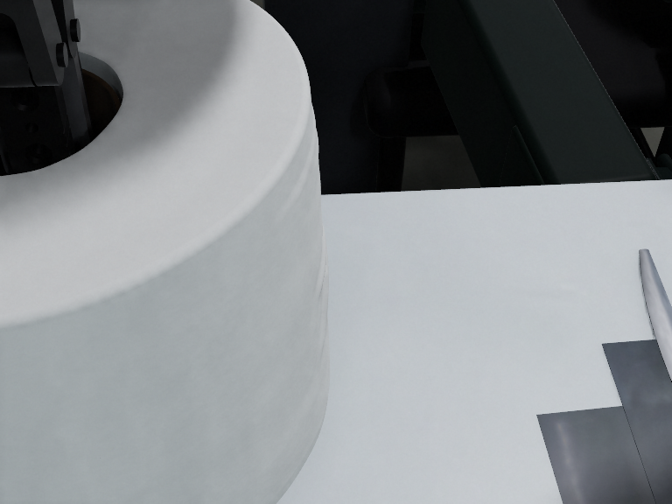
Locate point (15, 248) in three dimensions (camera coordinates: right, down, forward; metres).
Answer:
(-0.061, -0.001, 0.193)

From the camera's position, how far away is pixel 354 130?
1061mm

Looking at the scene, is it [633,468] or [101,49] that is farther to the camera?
[633,468]

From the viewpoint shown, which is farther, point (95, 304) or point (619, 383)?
point (619, 383)

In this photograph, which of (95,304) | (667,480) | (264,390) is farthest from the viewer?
(667,480)

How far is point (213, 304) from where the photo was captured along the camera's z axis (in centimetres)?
20.5

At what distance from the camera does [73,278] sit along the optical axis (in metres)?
0.19

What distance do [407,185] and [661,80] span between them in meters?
0.55

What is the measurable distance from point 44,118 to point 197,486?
3.58 inches

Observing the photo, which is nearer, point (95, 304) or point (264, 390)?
point (95, 304)

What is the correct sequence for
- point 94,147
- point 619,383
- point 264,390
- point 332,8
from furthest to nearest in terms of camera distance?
point 332,8 → point 619,383 → point 264,390 → point 94,147

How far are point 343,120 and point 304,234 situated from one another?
829 millimetres

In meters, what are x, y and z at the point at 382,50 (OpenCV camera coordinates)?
(0.046, -0.197, 0.990)

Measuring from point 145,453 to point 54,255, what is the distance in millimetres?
50

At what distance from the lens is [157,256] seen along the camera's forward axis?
19.2 centimetres

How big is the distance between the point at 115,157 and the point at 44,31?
32 millimetres

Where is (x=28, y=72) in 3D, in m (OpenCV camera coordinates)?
(-0.061, -0.036, 0.200)

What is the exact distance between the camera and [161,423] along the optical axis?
0.697ft

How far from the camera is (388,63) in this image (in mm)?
1002

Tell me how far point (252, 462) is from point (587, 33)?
2.968ft

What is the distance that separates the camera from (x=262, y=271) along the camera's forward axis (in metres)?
0.21

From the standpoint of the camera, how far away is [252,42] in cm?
24.5

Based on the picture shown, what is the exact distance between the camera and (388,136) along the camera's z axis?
1.00m
